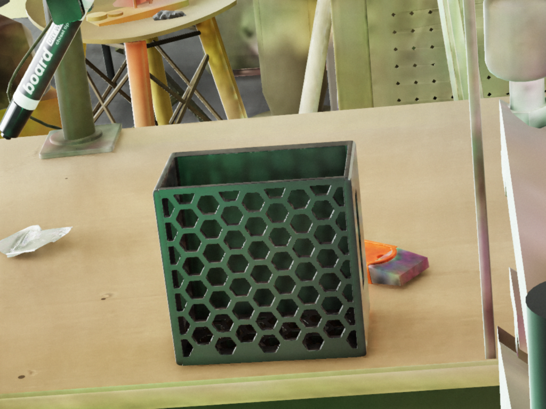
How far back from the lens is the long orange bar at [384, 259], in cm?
Along the camera's viewing axis, the long orange bar at [384, 259] is 116.8 cm out.
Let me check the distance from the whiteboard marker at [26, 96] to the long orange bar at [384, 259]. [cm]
The estimated distance from the long orange bar at [384, 259] to the whiteboard marker at [26, 96] is 30.7 cm.
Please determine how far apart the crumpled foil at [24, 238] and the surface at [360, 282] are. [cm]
Between the crumpled foil at [24, 238] and the surface at [360, 282], the distance is 39.7 cm.
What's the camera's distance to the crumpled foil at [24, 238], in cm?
In camera coordinates, the crumpled foil at [24, 238] has a depth of 131.8 cm.
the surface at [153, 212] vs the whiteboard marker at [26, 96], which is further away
Looking at the surface at [153, 212] and the whiteboard marker at [26, 96], the one further back is the surface at [153, 212].
